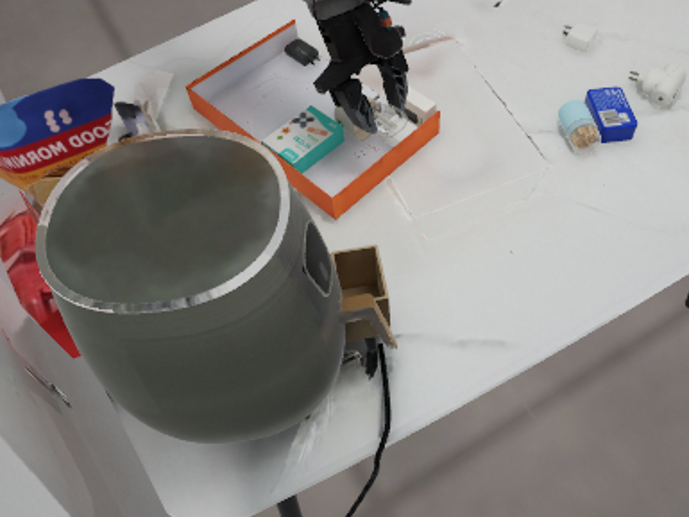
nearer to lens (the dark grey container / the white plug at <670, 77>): the dark grey container
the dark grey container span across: 23 centimetres
